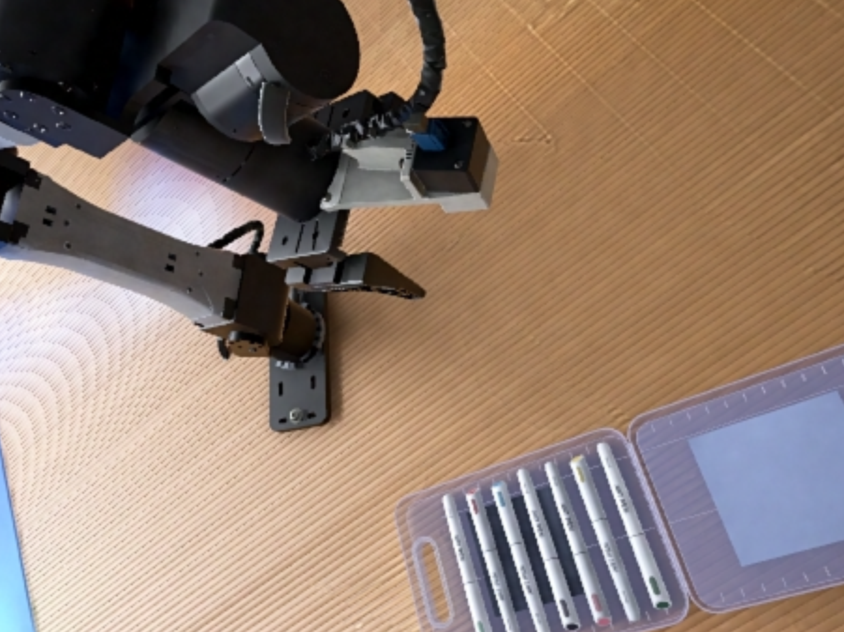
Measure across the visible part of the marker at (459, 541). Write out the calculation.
Physical size: about 7.8 cm
Opposite edges: (445, 493), (471, 583)
Apparent size = sqrt((471 - 445)^2 + (583 - 493)^2) = 94 px
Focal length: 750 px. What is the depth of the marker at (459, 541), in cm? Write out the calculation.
Depth = focal length * physical size / apparent size = 750 * 7.8 / 94 = 62.2 cm
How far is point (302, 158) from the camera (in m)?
0.40
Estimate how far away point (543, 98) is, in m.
0.75
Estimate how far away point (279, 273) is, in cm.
69.4
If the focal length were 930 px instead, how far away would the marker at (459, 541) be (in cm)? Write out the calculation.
Depth = focal length * physical size / apparent size = 930 * 7.8 / 94 = 77.2 cm
